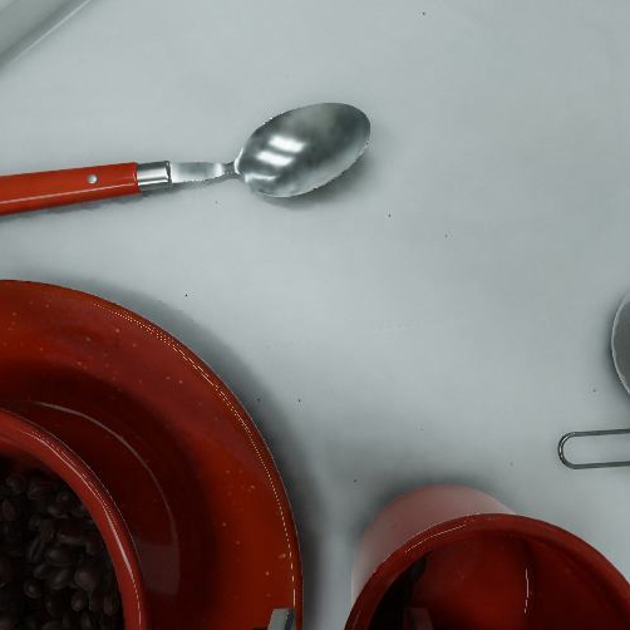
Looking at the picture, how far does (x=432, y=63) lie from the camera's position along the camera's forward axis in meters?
0.246

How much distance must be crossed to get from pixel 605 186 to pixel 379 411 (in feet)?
0.494

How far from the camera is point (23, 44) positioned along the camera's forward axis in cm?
25.7

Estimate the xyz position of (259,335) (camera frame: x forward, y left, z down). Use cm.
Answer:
(23.2, 2.5, 0.9)

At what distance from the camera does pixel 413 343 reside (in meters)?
0.228

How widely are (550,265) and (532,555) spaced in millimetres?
128

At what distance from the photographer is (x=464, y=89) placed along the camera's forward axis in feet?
0.798

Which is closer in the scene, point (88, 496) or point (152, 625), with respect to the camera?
point (88, 496)

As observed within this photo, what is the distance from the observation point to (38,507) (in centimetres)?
21.7

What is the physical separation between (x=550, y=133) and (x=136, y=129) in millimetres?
199

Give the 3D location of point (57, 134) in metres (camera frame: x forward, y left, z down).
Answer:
(0.251, 0.123, -0.086)

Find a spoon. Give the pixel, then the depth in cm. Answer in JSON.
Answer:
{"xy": [319, 136], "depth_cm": 23.4}

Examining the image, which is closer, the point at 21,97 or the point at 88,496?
the point at 88,496

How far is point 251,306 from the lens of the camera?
23.4cm

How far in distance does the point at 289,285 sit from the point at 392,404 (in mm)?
72

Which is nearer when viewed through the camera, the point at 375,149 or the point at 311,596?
the point at 311,596

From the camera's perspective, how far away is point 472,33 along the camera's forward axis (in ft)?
0.811

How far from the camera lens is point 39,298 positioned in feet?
0.711
